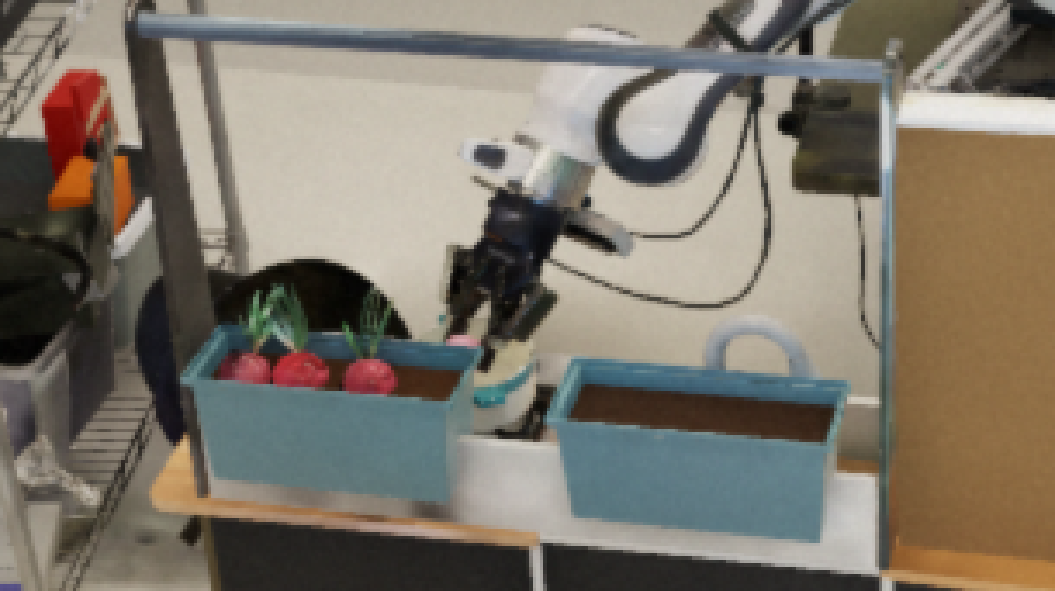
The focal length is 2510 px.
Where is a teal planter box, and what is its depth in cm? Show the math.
Position in the image: (669, 468)
Edges: (557, 434), (837, 462)
Span in the image = √((837 - 557)² + (462 - 434)²) = 281 px
Real span ≈ 25.1 cm
Depth = focal length × real span / span in the image = 2510 × 25.1 / 281 = 224.2 cm
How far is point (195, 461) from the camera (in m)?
2.409
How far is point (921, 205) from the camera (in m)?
2.128
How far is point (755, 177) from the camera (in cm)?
404.7
